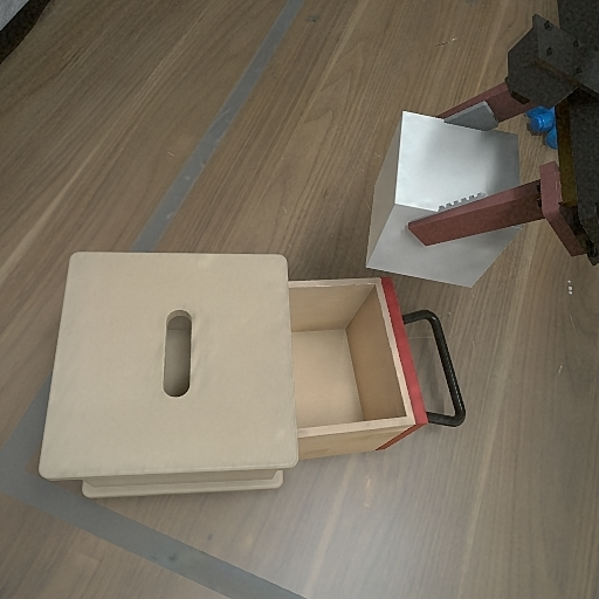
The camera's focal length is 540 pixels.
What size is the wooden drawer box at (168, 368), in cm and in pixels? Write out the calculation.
True span ~ 18.2 cm
Opposite edges: (168, 252), (168, 494)
Apparent span = 494 - 252 = 242 px
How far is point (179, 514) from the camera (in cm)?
40.5
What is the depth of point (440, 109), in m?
0.64
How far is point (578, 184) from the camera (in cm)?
21.0
